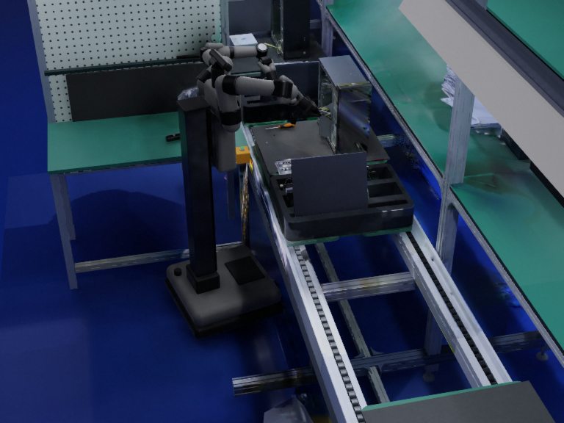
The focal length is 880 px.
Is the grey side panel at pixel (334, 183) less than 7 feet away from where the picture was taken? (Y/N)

N.

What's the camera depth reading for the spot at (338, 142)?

13.6 feet.

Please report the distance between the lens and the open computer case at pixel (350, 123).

13.5 feet.

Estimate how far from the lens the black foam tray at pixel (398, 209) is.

12.7 feet.

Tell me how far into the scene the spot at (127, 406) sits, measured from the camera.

13.3 feet.

